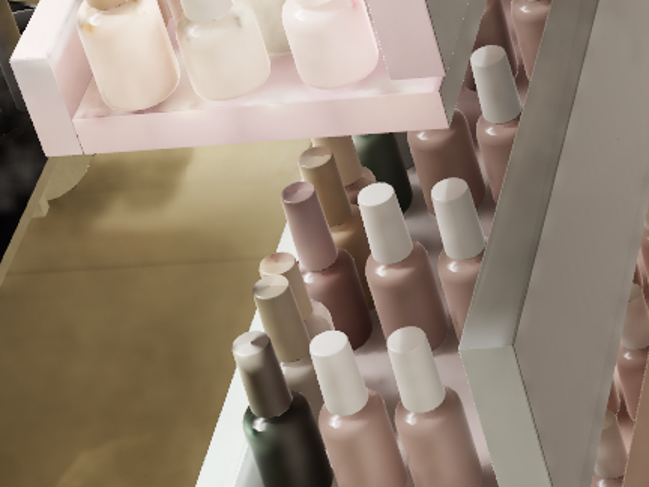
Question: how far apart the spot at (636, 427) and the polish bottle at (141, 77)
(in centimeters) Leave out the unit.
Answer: 37.7

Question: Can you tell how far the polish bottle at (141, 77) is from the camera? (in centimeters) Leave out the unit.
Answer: 96.1

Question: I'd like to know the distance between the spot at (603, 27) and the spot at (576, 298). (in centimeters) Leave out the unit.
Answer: 12.5

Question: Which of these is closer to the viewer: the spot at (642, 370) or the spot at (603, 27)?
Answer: spot at (603, 27)

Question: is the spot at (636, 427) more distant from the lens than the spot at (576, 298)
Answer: Yep

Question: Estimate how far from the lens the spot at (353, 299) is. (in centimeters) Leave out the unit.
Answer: 115.6

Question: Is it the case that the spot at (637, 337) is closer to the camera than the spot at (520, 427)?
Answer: Nope

